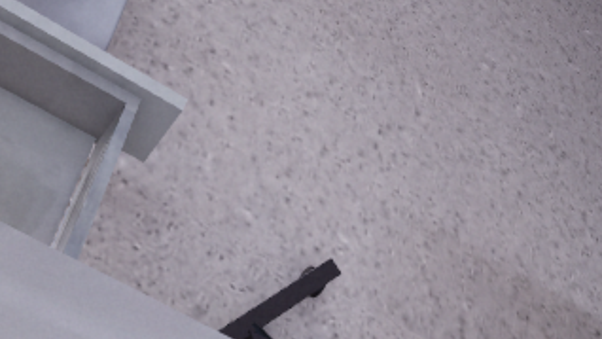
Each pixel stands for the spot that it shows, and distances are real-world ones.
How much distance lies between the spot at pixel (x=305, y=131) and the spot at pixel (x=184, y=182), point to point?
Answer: 35 centimeters
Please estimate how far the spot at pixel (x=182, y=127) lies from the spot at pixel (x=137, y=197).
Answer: 20 centimeters
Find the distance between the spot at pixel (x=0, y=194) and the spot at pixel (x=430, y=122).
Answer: 128 centimeters
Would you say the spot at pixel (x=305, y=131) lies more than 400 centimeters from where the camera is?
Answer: no
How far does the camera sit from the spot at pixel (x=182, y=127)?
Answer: 155 centimeters
